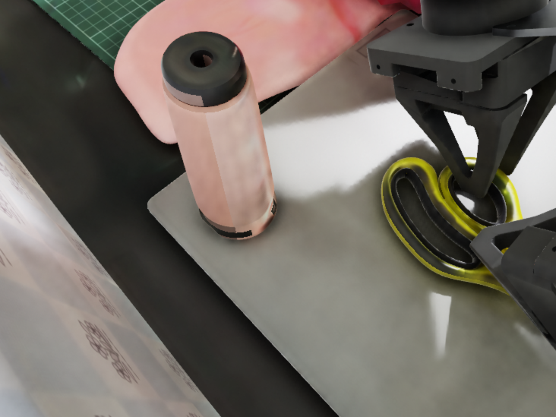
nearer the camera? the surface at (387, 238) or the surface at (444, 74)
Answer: surface at (444, 74)
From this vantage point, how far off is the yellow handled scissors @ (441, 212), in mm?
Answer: 266
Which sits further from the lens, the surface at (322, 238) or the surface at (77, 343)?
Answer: surface at (322, 238)
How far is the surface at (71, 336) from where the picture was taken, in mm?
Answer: 153
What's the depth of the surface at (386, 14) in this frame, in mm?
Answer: 363
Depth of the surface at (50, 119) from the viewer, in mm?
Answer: 348
